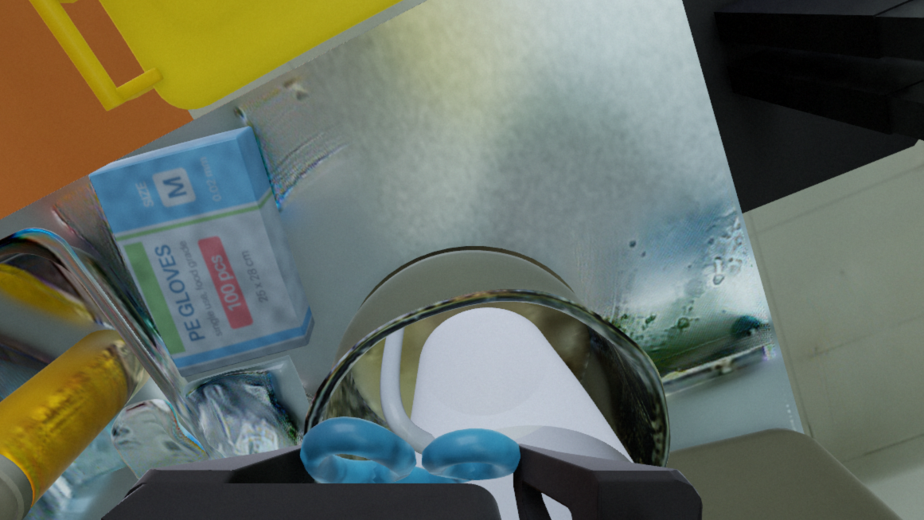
How far does the hand have to reach forward to get level with the yellow cylinder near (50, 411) (mm)? Answer: 184
In a straight line, how far is the blue glove box near (237, 292) from the fingertips (mm)? Answer: 274
Which direction and how far sideways to align the fingertips with the yellow cylinder (mm)? Count left as positive. Answer: +237
